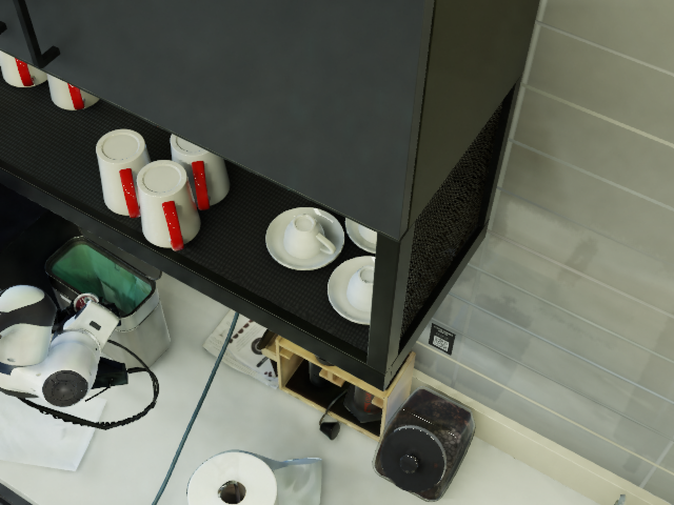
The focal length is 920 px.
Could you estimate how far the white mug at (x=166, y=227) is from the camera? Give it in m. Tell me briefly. About 1.36 m from the camera.
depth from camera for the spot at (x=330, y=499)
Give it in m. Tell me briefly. Looks like 1.84 m.
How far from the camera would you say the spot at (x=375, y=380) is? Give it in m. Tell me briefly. Somewhere near 1.30 m.
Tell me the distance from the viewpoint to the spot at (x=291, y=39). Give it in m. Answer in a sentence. The spot at (x=291, y=39) sits about 0.90 m away.
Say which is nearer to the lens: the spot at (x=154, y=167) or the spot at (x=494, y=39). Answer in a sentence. The spot at (x=494, y=39) is closest.
